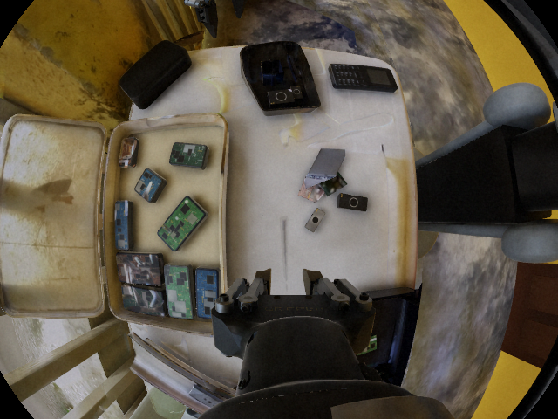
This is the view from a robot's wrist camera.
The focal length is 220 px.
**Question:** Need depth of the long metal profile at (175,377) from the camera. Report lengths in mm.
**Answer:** 260 mm

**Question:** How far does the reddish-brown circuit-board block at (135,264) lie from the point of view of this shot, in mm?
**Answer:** 270 mm

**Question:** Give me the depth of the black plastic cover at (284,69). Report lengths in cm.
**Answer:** 30.6 cm

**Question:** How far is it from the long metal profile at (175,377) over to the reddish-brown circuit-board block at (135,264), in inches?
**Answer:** 7.7 in

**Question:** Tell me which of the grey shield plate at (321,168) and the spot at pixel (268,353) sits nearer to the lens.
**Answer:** the spot at pixel (268,353)

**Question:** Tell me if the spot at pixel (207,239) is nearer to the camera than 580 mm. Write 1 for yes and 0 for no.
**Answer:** 1

